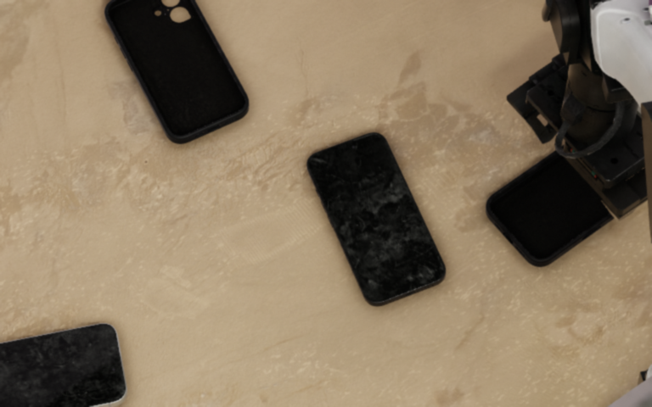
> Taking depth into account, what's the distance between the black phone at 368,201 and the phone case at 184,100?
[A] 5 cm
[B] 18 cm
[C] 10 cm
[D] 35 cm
[B] 18 cm
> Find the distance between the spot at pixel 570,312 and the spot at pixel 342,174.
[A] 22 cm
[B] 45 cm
[A] 22 cm
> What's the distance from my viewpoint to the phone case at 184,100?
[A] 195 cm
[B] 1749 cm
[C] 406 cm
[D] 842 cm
[A] 195 cm
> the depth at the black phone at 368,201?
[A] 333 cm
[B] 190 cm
[B] 190 cm
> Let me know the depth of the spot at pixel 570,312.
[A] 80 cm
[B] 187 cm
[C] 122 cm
[B] 187 cm
